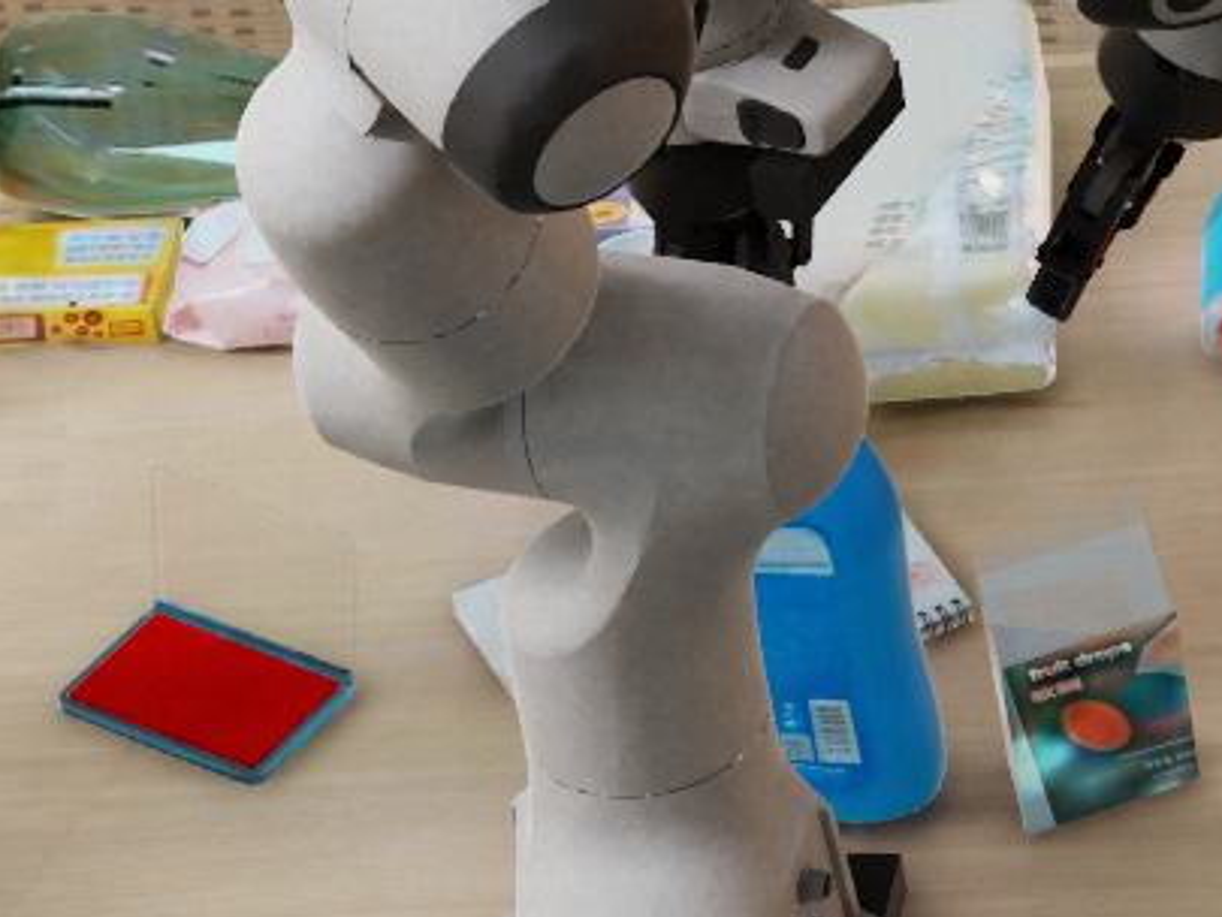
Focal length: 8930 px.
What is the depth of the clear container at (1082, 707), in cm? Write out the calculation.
Physical span ≈ 8.6 cm
Endpoints: (999, 722), (1186, 690)
Span in the image = √((1186 − 999)² + (722 − 690)²) = 190 px
Distance = focal length × physical span / span in the image = 8930 × 8.6 / 190 = 404.2 cm
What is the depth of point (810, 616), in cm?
401.5
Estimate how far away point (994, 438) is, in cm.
430.2
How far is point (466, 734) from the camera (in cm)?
420.0
